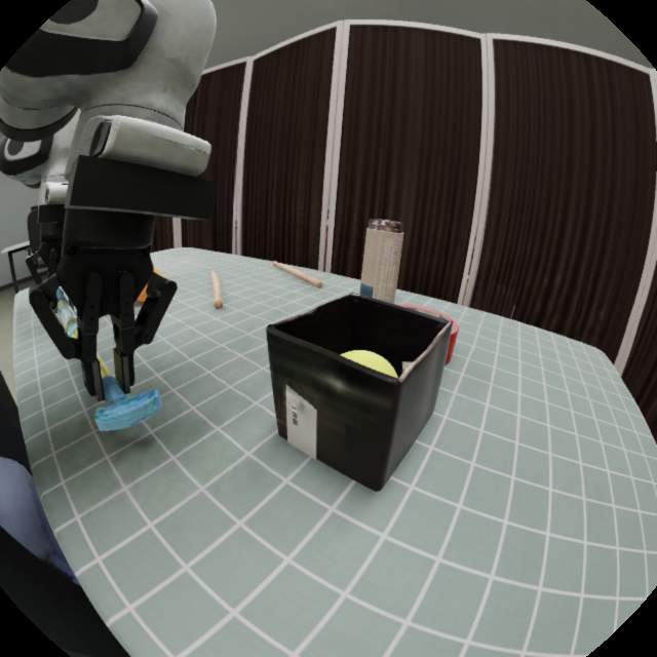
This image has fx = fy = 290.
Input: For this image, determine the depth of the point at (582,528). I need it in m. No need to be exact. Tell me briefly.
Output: Roughly 0.12 meters from the viewpoint.
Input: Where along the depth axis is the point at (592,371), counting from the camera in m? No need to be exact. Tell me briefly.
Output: 0.34 meters.
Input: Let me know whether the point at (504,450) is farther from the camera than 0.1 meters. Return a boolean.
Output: true
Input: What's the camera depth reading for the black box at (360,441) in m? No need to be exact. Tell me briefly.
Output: Somewhere near 0.17 meters.
